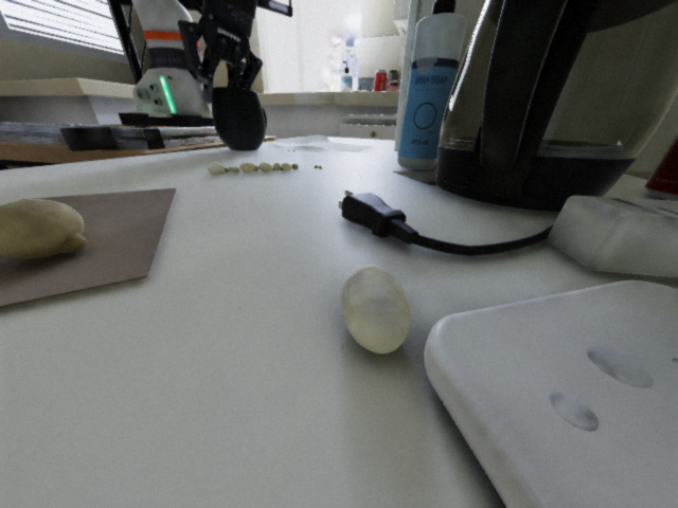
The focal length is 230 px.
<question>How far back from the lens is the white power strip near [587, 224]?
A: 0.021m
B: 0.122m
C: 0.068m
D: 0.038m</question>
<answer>B</answer>
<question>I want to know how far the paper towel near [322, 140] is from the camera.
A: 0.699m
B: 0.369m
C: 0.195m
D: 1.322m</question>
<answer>A</answer>
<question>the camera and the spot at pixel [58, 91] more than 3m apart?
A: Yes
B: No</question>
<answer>B</answer>
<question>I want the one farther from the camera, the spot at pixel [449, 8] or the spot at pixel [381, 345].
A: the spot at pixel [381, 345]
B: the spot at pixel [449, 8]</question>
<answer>B</answer>
